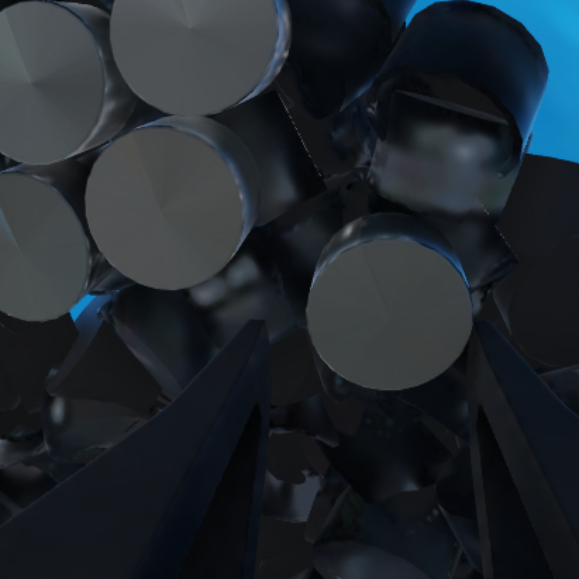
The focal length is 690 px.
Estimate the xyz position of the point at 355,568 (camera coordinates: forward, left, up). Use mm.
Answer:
(138, -12, -59)

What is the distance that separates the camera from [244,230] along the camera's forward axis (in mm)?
113

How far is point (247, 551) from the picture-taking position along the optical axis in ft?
0.350

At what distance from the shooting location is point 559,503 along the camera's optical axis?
2.60 inches

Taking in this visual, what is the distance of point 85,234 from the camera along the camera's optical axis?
115mm

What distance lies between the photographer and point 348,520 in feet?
0.448

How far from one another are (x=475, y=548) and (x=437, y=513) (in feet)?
0.045

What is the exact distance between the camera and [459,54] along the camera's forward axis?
0.106 m

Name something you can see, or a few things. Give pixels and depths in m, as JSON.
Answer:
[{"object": "dark grey cap", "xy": [399, 331], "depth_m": 0.114}]

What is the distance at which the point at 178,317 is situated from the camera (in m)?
0.143

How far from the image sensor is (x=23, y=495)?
0.163m

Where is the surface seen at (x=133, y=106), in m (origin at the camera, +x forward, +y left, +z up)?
(0.122, 0.029, 0.033)

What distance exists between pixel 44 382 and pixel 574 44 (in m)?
0.137
